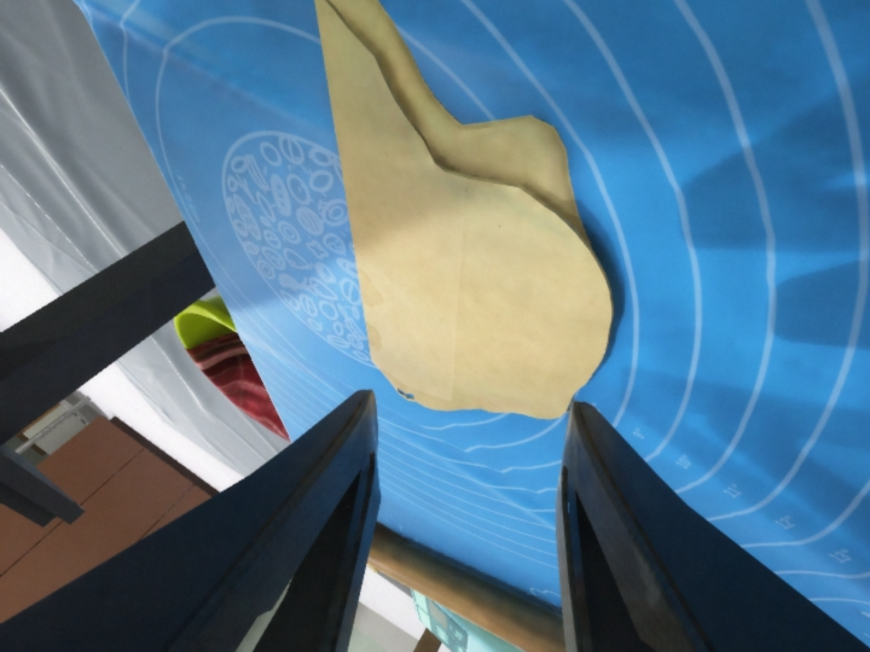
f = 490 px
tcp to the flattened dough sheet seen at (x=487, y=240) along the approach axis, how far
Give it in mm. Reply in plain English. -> 33 mm from the fingertips.
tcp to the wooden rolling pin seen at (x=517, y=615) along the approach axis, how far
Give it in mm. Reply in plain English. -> 77 mm from the fingertips.
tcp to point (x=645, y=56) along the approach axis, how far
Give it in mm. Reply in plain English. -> 15 mm from the fingertips.
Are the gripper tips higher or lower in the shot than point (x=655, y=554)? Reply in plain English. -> In the shot, the gripper tips appear higher than point (x=655, y=554).
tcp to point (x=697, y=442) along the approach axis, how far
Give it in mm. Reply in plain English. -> 17 mm from the fingertips.
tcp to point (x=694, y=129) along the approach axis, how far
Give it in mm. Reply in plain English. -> 12 mm from the fingertips.
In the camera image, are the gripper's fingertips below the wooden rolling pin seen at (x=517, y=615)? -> No.
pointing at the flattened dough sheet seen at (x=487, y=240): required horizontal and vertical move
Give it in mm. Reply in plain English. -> Needs 3 mm to the right and 25 mm up to point at the flattened dough sheet seen at (x=487, y=240).
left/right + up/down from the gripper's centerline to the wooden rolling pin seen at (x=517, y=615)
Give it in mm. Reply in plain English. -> Correction is 26 mm to the right and 224 mm down.
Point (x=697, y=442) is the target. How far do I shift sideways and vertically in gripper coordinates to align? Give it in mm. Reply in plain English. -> To line the gripper up with point (x=697, y=442) in its own frame, it should move 56 mm to the right and 20 mm down.
